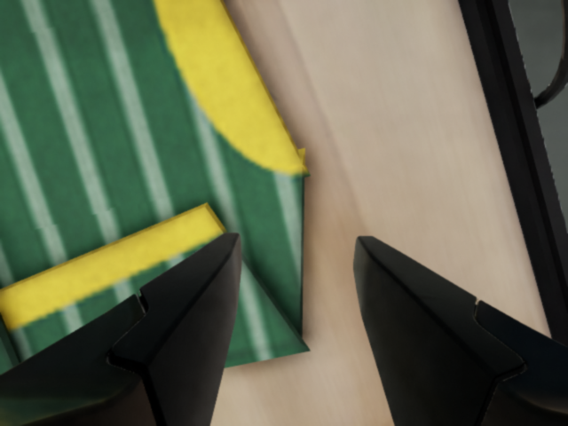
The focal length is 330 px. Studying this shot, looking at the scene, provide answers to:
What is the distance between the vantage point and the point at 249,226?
14.1 centimetres

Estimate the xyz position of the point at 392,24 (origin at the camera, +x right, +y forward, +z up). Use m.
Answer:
(0.044, 0.133, 0.076)

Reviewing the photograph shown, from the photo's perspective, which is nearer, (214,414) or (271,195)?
(271,195)

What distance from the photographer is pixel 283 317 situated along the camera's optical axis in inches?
5.65

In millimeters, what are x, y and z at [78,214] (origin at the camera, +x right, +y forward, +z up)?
(-88, 142, -1)

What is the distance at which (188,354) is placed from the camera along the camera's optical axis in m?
0.049

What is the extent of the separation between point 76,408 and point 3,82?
16.0 cm

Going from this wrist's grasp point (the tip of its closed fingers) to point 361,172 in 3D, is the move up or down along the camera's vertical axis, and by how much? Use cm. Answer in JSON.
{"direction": "up", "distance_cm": 2.9}

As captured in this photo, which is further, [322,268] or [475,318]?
[322,268]

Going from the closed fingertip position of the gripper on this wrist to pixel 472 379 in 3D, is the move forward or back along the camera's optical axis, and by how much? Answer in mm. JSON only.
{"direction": "back", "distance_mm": 49}

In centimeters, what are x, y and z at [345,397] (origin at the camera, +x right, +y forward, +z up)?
(3.0, 15.9, -8.9)

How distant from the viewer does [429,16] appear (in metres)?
0.133

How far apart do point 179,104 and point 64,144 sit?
51 millimetres

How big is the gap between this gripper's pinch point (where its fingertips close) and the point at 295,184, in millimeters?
55

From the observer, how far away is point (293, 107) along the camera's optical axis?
139 millimetres

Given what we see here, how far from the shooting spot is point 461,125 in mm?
139

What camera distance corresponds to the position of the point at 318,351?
0.155 metres

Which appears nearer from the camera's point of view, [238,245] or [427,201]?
[238,245]

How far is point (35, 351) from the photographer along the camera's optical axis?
147 mm

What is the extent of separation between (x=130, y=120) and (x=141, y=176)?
0.023m

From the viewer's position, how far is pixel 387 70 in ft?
0.446

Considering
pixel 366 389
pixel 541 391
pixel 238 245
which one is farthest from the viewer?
pixel 366 389

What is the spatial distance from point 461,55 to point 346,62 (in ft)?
0.154

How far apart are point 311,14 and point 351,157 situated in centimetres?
6.0

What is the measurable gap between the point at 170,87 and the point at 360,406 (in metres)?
0.168

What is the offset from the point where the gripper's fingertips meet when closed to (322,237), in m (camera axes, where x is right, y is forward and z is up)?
(0.013, 0.058, 0.000)

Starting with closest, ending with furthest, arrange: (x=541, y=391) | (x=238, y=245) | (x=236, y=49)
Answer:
1. (x=541, y=391)
2. (x=238, y=245)
3. (x=236, y=49)
